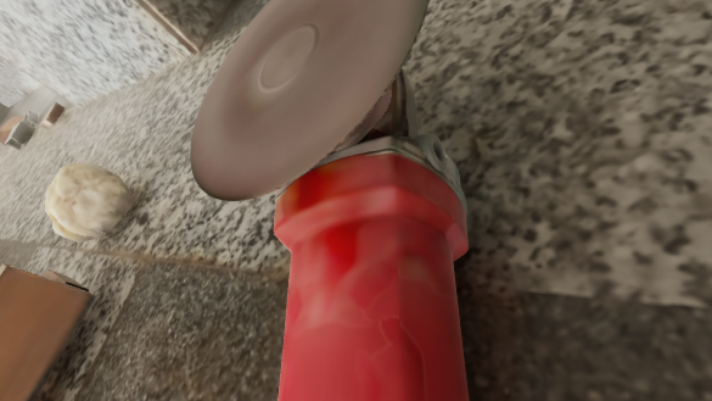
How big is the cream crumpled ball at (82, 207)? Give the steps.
Real span ≈ 8.3 cm
Edges: (64, 237), (107, 170)
Apparent span = √((107 - 64)² + (237 - 170)²) = 80 px
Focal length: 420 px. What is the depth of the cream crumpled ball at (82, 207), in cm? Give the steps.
Depth = focal length · real span / apparent span = 420 · 8.3 / 80 = 43.6 cm
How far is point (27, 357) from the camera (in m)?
0.328
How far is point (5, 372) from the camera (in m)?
0.319
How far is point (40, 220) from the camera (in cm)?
65.0
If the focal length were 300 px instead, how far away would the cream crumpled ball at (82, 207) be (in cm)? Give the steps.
Depth = focal length · real span / apparent span = 300 · 8.3 / 80 = 31.1 cm
